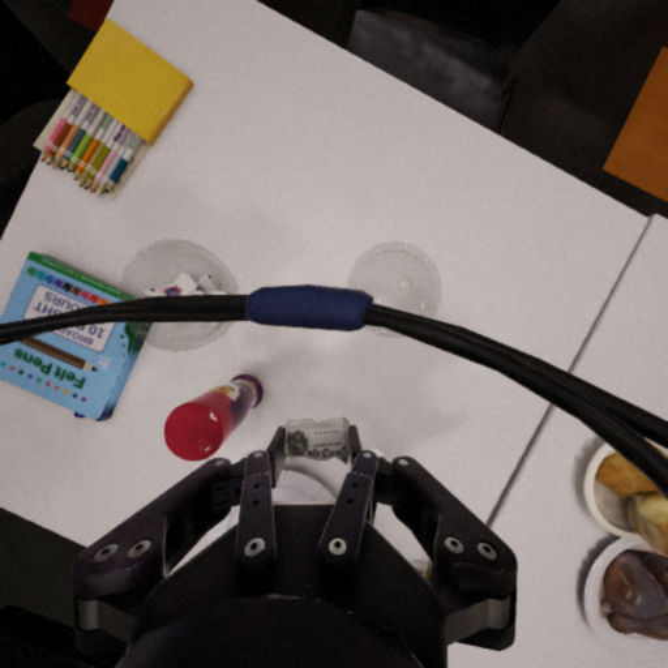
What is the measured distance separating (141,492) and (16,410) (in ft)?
0.653

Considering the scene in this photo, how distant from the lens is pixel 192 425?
0.186m

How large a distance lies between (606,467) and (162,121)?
28.95 inches

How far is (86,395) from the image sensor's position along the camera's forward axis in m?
0.288

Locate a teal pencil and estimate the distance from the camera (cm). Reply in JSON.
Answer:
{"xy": [133, 148], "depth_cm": 28.8}

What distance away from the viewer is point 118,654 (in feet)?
1.073

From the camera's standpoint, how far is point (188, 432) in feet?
0.610

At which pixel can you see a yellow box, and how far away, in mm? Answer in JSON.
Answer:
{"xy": [123, 71], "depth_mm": 281}

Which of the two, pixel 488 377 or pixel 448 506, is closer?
pixel 448 506

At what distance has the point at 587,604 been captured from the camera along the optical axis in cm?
31.3

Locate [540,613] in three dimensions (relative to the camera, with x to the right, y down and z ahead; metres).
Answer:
(0.297, 0.402, 0.325)

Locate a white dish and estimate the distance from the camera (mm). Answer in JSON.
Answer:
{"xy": [611, 513], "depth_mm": 317}

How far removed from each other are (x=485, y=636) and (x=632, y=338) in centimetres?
44.9

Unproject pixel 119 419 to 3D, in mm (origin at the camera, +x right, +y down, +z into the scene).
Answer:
(-290, 116, 306)

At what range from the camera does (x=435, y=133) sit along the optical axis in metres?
0.300

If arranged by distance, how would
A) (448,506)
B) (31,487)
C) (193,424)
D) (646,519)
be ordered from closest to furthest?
(448,506)
(193,424)
(646,519)
(31,487)

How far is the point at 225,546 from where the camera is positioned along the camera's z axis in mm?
76

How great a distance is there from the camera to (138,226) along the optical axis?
0.978 ft

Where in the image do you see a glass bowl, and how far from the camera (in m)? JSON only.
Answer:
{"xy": [149, 269], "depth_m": 0.265}

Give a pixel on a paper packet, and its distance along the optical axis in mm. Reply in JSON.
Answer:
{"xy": [316, 439], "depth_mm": 158}

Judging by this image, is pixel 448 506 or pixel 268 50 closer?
pixel 448 506

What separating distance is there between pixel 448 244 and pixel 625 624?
0.552 metres
